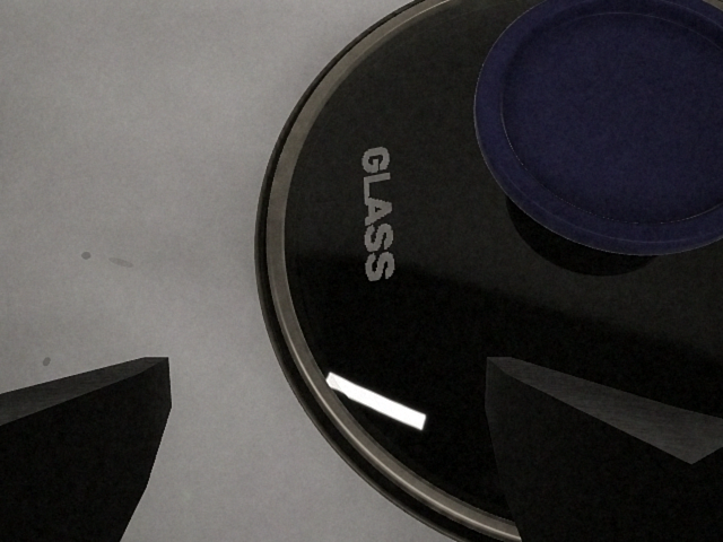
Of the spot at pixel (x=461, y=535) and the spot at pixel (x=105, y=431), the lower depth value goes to the spot at pixel (x=105, y=431).
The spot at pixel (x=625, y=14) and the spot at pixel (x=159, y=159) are 0.215 m apart.
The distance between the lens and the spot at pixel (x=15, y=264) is 0.300 m.
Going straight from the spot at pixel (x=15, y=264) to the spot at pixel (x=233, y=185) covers 0.096 m.
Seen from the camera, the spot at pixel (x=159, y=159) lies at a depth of 0.313 m.
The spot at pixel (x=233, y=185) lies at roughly 0.306 m from the camera.
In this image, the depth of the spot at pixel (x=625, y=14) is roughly 0.154 m.
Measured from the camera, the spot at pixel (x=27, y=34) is 0.344 m away.
